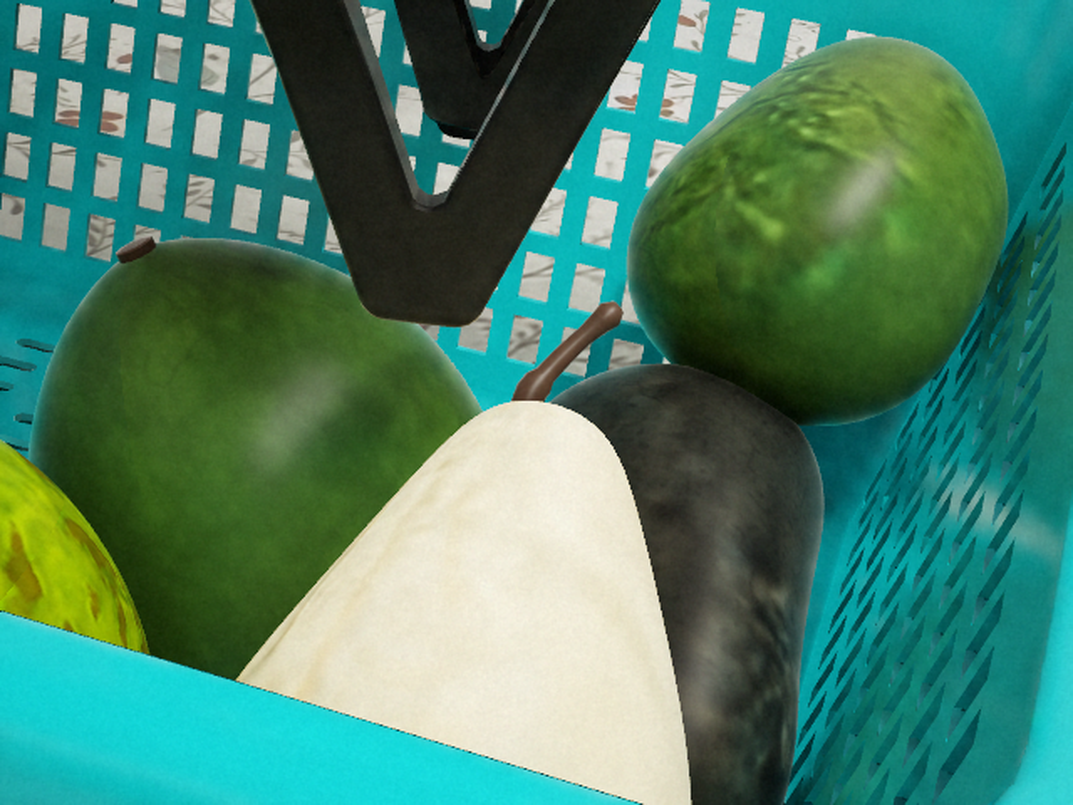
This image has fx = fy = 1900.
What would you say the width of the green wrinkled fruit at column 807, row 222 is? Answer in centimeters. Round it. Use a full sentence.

A gripper closing on the green wrinkled fruit at column 807, row 222 needs an opening of about 5 cm.

